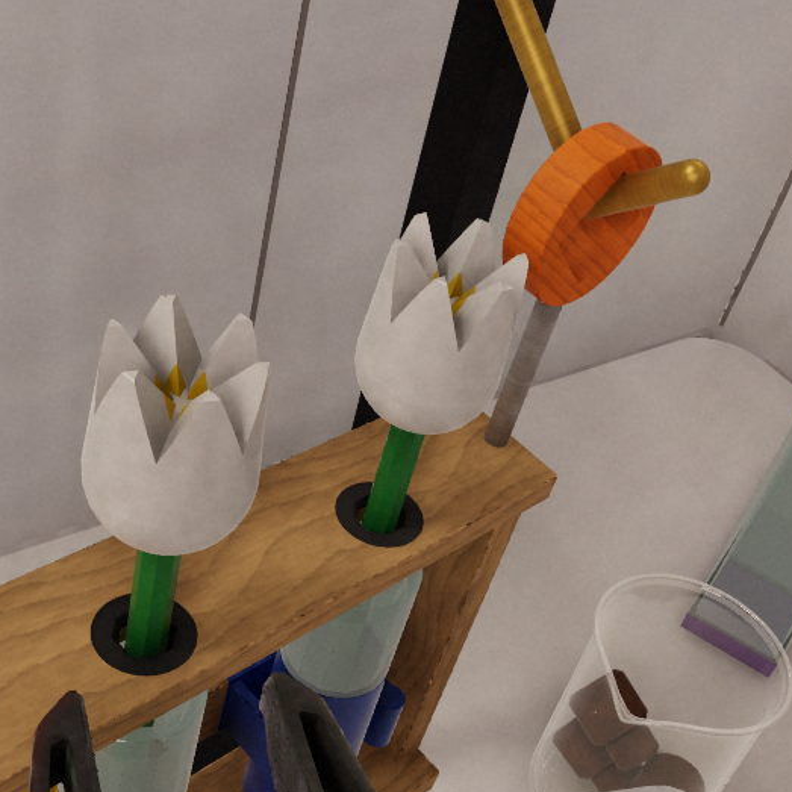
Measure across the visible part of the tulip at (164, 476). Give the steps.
Physical span ≈ 2.8 cm
Edges: (81, 461), (255, 494)
Span in the image = √((255 - 81)² + (494 - 461)²) = 177 px
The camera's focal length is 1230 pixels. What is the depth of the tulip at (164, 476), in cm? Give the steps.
Distance = focal length · physical span / span in the image = 1230 · 2.8 / 177 = 19.5 cm
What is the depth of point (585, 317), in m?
0.751
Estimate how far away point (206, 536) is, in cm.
19.6
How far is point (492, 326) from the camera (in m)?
0.221
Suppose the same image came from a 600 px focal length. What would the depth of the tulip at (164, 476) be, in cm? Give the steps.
Distance = focal length · physical span / span in the image = 600 · 2.8 / 177 = 9.5 cm
